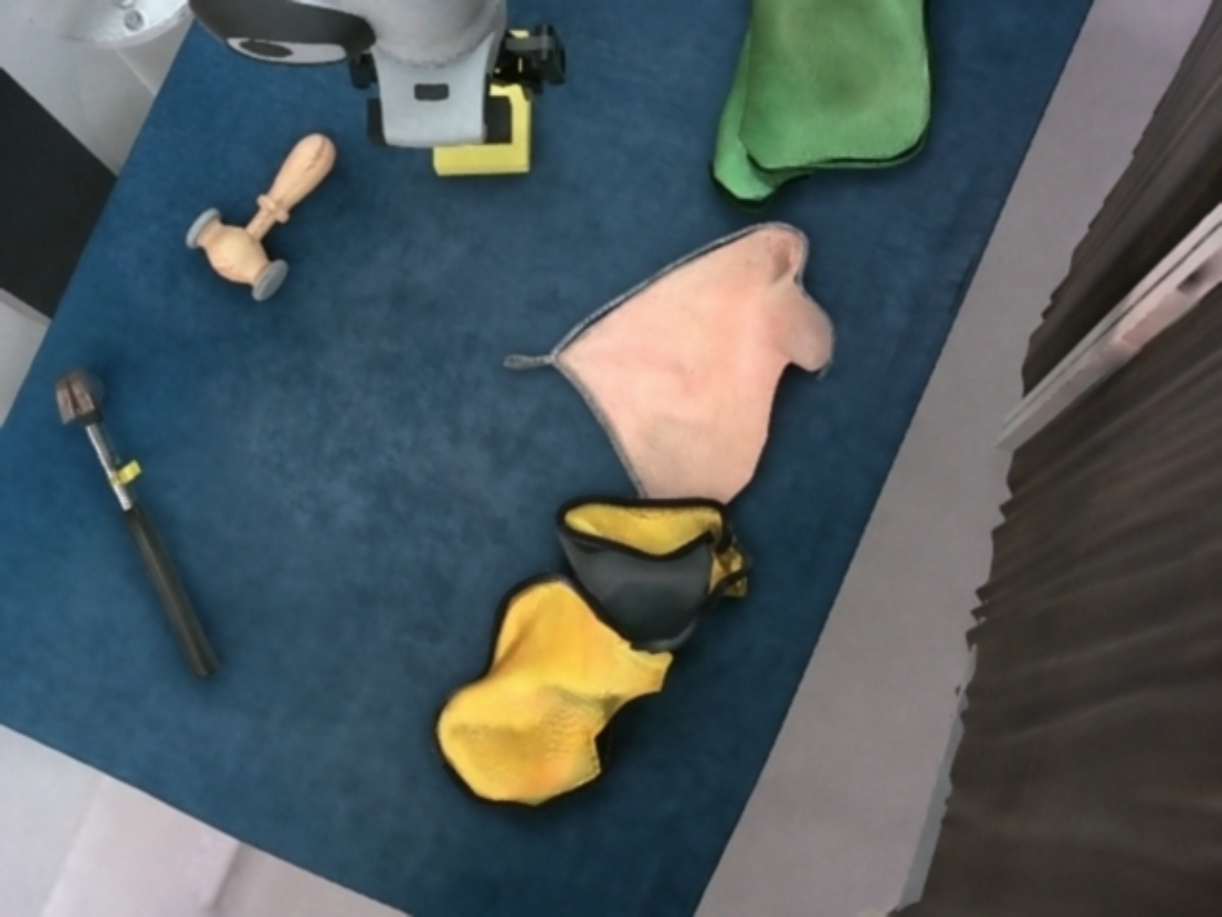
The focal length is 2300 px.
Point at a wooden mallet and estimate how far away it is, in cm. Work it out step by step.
Location: (252, 266)
Edges: (219, 274), (333, 145)
Size in the image = sqrt((333 - 219)^2 + (274 - 145)^2) = 172 px
Actual size: about 12.3 cm
Distance = focal length * actual size / size in the image = 2300 * 12.3 / 172 = 164.5 cm
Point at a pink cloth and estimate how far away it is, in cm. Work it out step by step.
Location: (715, 329)
Edges: (644, 280), (753, 473)
Size in the image = sqrt((753 - 644)^2 + (473 - 280)^2) = 222 px
Actual size: about 16.0 cm
Distance = focal length * actual size / size in the image = 2300 * 16.0 / 222 = 165.8 cm
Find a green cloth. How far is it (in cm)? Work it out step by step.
Location: (846, 58)
Edges: (724, 106), (931, 106)
Size in the image = 931 - 724 = 207 px
Actual size: about 14.7 cm
Distance = focal length * actual size / size in the image = 2300 * 14.7 / 207 = 163.3 cm
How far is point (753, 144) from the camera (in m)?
1.626
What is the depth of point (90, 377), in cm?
164.1
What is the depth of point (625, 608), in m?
1.549
